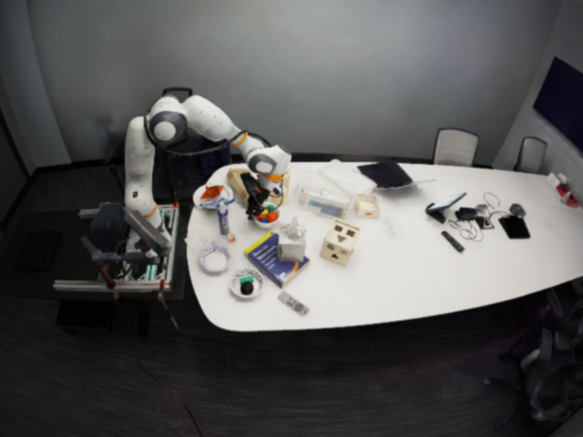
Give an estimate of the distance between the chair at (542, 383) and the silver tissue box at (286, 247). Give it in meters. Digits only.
1.8
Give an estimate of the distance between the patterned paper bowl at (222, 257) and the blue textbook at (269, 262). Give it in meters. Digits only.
0.2
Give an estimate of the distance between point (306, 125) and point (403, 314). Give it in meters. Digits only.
2.2
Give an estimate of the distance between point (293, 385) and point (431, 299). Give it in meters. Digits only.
1.0
